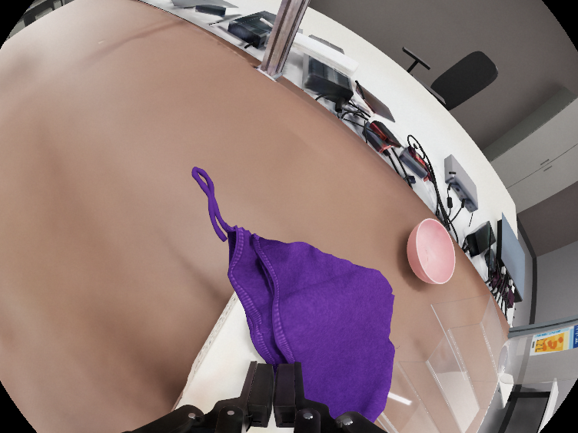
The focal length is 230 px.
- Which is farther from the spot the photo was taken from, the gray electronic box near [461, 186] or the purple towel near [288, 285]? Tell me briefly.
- The gray electronic box, I'd say.
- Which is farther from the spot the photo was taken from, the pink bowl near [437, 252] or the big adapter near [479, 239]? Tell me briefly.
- The big adapter, I'd say.
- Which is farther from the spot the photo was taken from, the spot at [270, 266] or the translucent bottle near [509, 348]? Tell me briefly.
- The translucent bottle near [509, 348], I'd say.
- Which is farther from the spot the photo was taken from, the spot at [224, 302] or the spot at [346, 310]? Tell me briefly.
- The spot at [224, 302], I'd say.
